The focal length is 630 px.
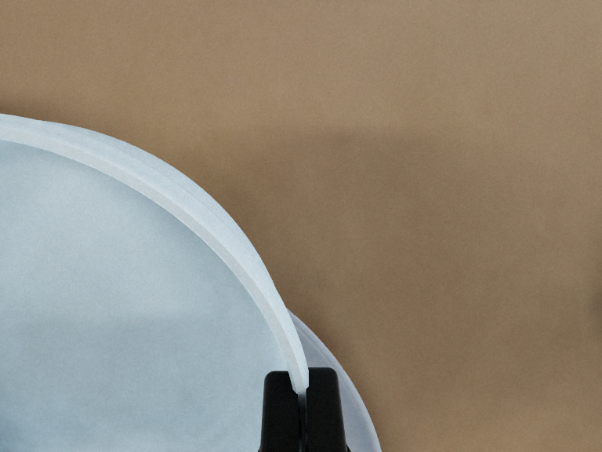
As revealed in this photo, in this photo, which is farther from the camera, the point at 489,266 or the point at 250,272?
the point at 489,266

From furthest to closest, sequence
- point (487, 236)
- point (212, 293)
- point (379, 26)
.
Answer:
point (487, 236) > point (379, 26) > point (212, 293)

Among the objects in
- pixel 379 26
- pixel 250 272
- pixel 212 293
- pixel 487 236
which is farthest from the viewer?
pixel 487 236

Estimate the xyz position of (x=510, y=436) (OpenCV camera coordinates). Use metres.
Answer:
(0.082, 0.082, 0.247)

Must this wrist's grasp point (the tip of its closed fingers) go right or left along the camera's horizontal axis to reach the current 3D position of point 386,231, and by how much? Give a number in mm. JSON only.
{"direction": "right", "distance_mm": 29}

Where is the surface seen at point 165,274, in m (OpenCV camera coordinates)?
(-0.032, 0.011, 0.150)

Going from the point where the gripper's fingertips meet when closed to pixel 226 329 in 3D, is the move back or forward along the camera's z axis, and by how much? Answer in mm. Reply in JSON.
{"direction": "forward", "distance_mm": 27}

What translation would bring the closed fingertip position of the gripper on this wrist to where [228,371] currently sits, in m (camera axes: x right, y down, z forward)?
(-0.018, 0.000, 0.031)

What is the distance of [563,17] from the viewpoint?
19.2 cm

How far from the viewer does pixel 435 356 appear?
0.236 meters

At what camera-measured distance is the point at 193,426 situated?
166mm

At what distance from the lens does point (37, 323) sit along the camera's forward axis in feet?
0.514

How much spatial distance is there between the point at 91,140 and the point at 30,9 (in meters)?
0.118

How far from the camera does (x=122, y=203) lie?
0.143m

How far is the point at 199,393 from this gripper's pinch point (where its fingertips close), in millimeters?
43

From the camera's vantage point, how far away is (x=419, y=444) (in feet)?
0.821

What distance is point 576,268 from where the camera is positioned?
0.221 metres

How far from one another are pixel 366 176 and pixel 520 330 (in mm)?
82

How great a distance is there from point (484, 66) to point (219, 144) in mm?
88

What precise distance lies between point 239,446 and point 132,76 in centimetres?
11.9

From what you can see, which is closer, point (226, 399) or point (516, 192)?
point (226, 399)

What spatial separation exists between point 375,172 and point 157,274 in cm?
9.0

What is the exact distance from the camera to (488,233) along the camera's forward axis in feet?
0.714

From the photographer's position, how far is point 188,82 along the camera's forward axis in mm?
203

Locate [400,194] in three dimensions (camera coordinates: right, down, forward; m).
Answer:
(0.034, -0.011, 0.214)

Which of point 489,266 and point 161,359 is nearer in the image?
point 161,359

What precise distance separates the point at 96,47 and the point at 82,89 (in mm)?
14
